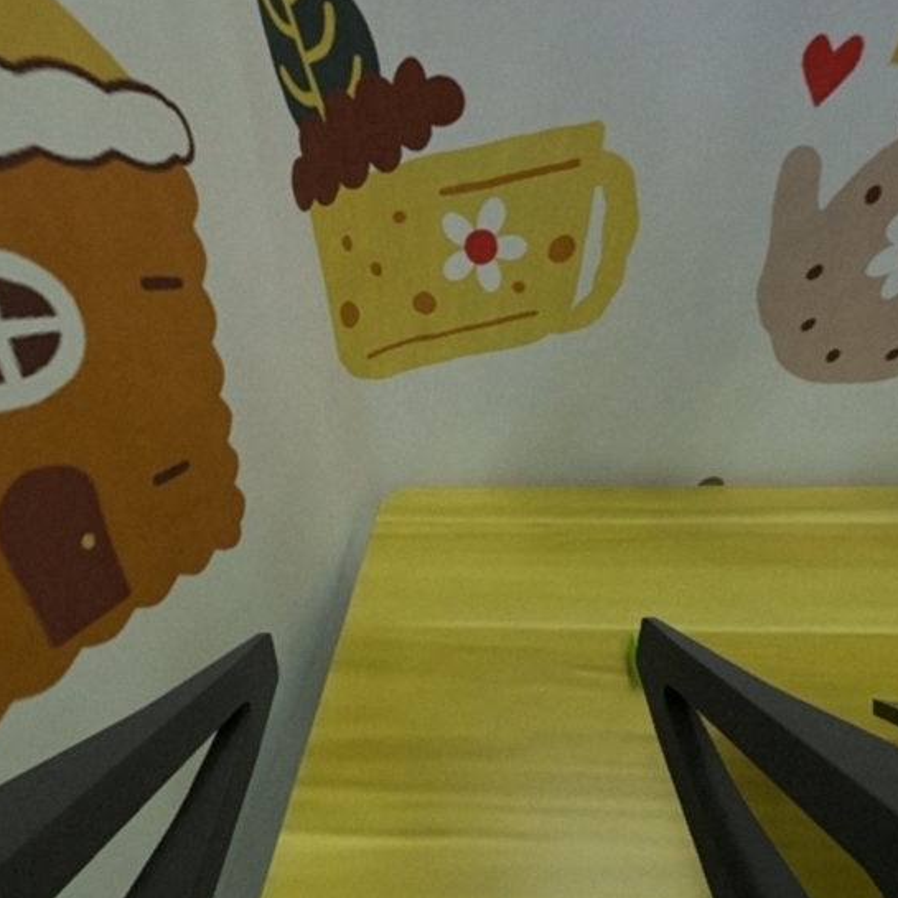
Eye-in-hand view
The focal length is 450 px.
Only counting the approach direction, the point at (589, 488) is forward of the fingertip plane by 388 millimetres.
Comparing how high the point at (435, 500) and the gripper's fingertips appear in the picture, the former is higher.
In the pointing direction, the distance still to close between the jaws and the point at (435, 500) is 370 millimetres.
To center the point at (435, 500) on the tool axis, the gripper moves 22 millimetres to the left and 148 millimetres down.
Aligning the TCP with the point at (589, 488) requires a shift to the right.
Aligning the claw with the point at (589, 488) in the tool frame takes 156 millimetres to the right and 142 millimetres down.
